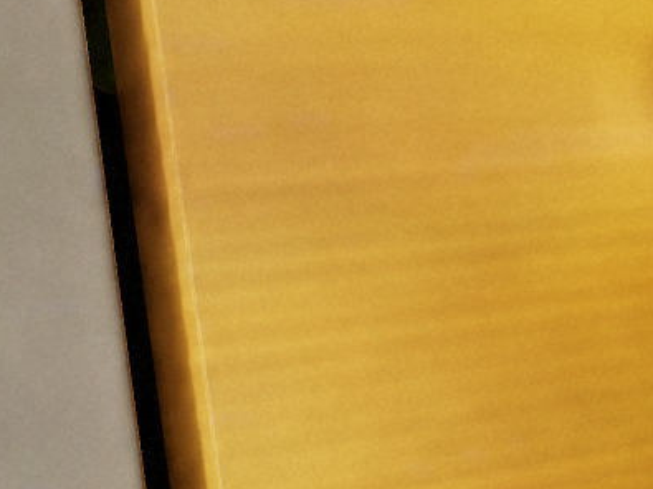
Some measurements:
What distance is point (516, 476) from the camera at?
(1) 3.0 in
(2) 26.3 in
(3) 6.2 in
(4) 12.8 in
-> 3
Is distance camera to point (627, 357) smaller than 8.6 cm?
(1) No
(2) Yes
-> 1
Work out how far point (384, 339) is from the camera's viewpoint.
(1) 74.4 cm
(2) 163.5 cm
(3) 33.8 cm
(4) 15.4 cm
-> 4
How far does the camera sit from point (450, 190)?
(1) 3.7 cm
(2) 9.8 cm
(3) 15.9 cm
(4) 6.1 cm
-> 3
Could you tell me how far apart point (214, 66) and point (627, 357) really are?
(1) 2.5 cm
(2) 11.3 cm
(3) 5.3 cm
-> 3
